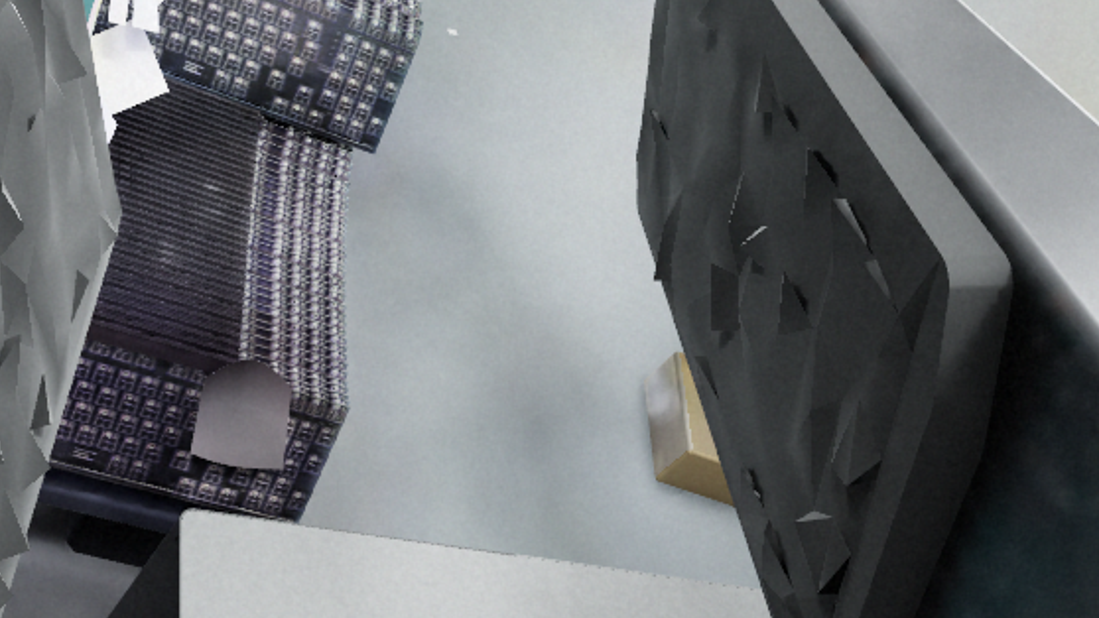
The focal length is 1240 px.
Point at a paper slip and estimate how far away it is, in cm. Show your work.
Position in the image: (237, 404)
Edge pixels: (198, 408), (287, 418)
Apparent size = √((287 − 198)² + (418 − 408)²) = 90 px
Actual size ≈ 7.5 cm
Distance = focal length × actual size / apparent size = 1240 × 7.5 / 90 = 103.3 cm
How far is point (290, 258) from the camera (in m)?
1.15
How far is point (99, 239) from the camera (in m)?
0.08
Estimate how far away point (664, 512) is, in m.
1.60
